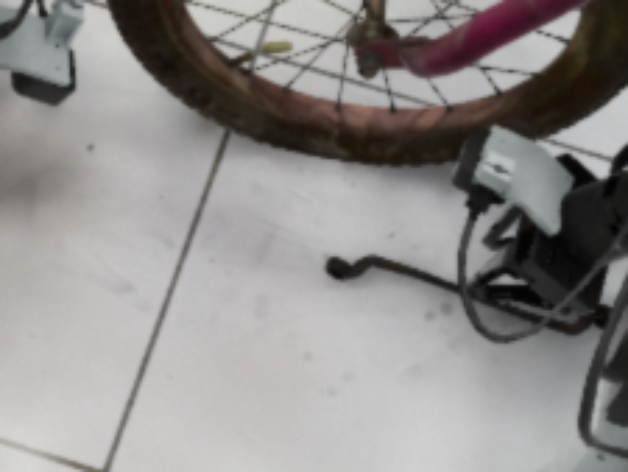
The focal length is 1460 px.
[request] How far away does the black ring wrench @ x=344, y=272 sit from the point where this was shot? Answer in a sentence.
[reply] It's about 1.131 metres away.
[request] how far between the black ring wrench @ x=344, y=272 and the spot at pixel x=389, y=230
Answer in a sentence.
[reply] That's roughly 0.070 metres.
[request] Would you say the spot at pixel x=216, y=414 sits under 0.7 metres away from the camera? Return a boolean.
[reply] False
[request] What is the true 3D distance from the spot at pixel x=124, y=129 to the spot at pixel x=325, y=263? Tell me briefly.
[reply] About 0.199 metres apart.
